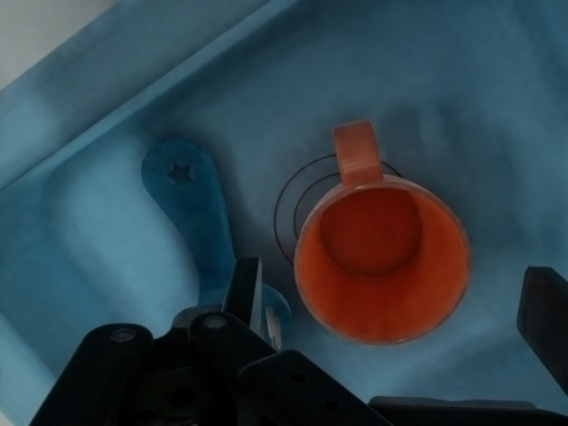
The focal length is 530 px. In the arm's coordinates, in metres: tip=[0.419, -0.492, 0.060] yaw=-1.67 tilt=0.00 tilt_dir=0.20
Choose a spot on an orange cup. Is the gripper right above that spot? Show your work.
Orange cup: pixel (368, 273)
Going straight down, the gripper lands at: (367, 225)
Gap right in the image: about 0.002 m
Gap up in the image: about -0.021 m
Image right, in the arm's axes = (cos(yaw), sin(yaw)) = (cos(-1.67), sin(-1.67)) = (-0.099, -0.995)
Image up, in the arm's axes = (-sin(yaw), cos(yaw)) = (0.995, -0.099)
Move = gap right * image right + gap up * image up = 0.002 * (-0.099, -0.995) + (-0.021) * (0.995, -0.099) = (-0.021, 0.000) m
New position = tip + move = (0.419, -0.492) + (-0.021, 0.000) = (0.398, -0.492) m
Distance to move = sqrt((-0.021)^2 + 0.000^2) = 0.021 m
Lined up (within 0.02 m)? 0.021 >= 0.02, so no
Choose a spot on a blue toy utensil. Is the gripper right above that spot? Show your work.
Blue toy utensil: pixel (210, 230)
Going straight down, the gripper lands at: (367, 225)
Gap right in the image: about -0.062 m
Gap up in the image: about -0.002 m
Image right, in the arm's axes = (cos(yaw), sin(yaw)) = (cos(-1.67), sin(-1.67)) = (-0.099, -0.995)
Image up, in the arm's axes = (-sin(yaw), cos(yaw)) = (0.995, -0.099)
Move = gap right * image right + gap up * image up = -0.062 * (-0.099, -0.995) + (-0.002) * (0.995, -0.099) = (0.004, 0.062) m
New position = tip + move = (0.419, -0.492) + (0.004, 0.062) = (0.423, -0.430) m
Distance to move = sqrt(0.004^2 + 0.062^2) = 0.062 m
Lined up (within 0.02 m)? 0.062 >= 0.02, so no
